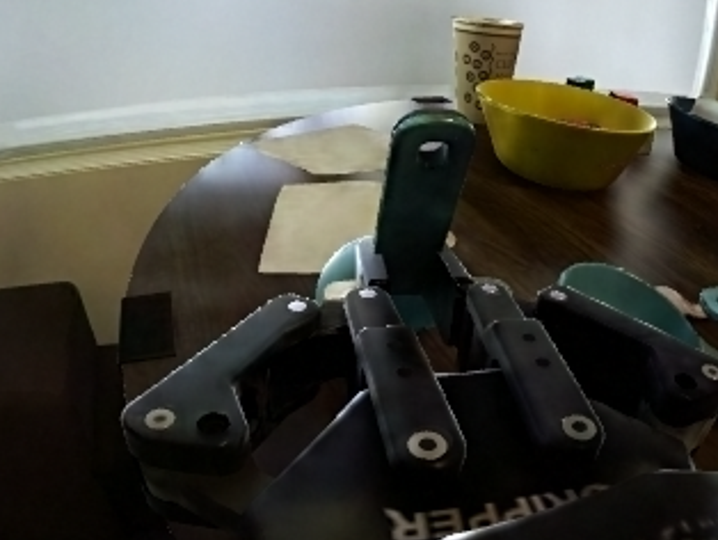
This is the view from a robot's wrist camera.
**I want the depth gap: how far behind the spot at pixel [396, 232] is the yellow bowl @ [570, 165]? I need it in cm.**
22.0

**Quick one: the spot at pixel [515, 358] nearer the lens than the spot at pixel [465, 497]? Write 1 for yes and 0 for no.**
0

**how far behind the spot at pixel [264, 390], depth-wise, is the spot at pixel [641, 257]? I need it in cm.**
19.9

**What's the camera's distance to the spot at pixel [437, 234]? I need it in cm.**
14.4

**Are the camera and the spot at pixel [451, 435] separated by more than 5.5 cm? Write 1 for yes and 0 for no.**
1

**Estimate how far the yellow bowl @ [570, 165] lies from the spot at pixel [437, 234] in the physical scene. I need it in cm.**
27.3

